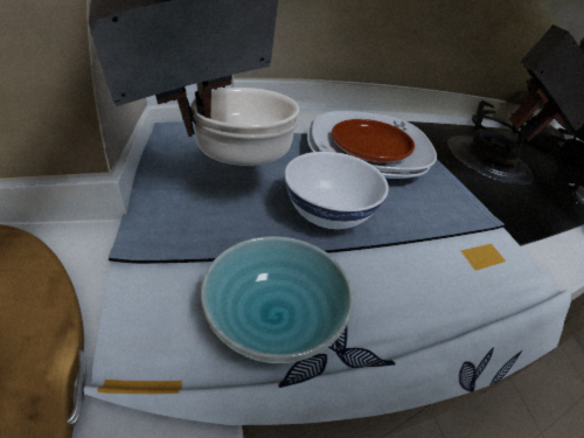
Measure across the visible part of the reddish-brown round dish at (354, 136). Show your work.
Actual size ≈ 13.6 cm
Opposite edges: (331, 132), (414, 149)
Size in the image = √((414 − 331)² + (149 − 132)²) = 85 px
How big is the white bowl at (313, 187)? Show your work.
Actual size ≈ 11.3 cm
Opposite edges: (287, 190), (388, 190)
Size in the image = 388 − 287 = 101 px
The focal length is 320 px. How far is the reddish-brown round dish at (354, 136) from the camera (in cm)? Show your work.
Depth = focal length × actual size / size in the image = 320 × 13.6 / 85 = 51.2 cm
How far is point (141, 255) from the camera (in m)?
0.297
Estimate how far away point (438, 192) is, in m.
0.470
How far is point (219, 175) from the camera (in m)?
0.439
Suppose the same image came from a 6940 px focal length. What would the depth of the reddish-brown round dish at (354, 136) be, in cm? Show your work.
Depth = focal length × actual size / size in the image = 6940 × 13.6 / 85 = 1110.4 cm
